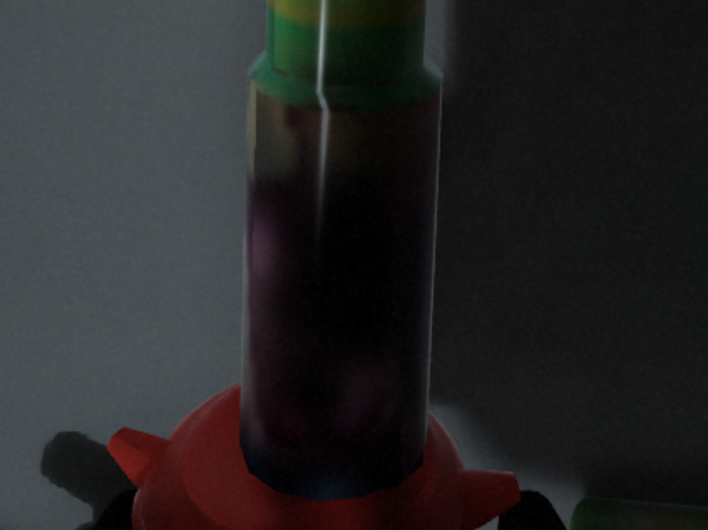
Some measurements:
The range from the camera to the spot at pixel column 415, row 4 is 2.6in.
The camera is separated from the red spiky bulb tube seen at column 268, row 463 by 3.2in.
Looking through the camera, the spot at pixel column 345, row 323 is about 2.9in away.
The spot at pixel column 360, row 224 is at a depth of 2.7in.
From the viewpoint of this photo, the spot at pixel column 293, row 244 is 2.8in away.
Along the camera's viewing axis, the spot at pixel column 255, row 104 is 2.7in out.
